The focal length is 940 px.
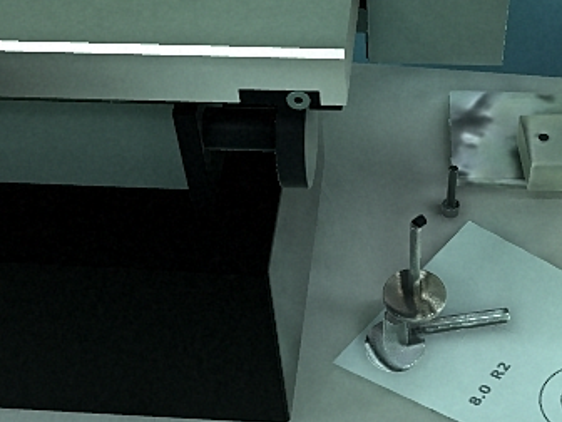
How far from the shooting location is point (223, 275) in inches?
16.07

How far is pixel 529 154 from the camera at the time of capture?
57.8 centimetres

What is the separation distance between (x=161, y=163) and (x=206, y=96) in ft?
0.29

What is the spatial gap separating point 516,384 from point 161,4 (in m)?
0.28

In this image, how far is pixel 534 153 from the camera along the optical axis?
57.8cm

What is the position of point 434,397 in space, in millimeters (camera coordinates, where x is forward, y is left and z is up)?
(502, -82, -101)

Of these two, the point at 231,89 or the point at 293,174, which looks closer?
the point at 231,89

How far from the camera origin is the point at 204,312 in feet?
1.41

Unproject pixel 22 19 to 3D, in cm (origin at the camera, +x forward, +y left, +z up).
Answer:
(35.1, 9.3, 7.0)

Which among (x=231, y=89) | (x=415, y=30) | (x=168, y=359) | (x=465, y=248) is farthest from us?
(x=465, y=248)

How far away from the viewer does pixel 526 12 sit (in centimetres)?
124.2

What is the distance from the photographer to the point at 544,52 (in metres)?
1.29

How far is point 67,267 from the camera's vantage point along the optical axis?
418mm

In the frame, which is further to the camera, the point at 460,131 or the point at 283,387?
the point at 460,131

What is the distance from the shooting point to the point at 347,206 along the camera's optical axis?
23.83 inches

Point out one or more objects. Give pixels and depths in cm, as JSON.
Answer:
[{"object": "white paper sheet", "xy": [551, 375], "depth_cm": 50.4}, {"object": "black knob", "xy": [296, 168], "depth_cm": 38.3}, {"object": "short block", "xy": [556, 143], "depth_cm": 58.3}]

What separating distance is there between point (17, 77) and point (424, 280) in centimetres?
25.3

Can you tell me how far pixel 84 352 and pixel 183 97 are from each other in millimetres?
174
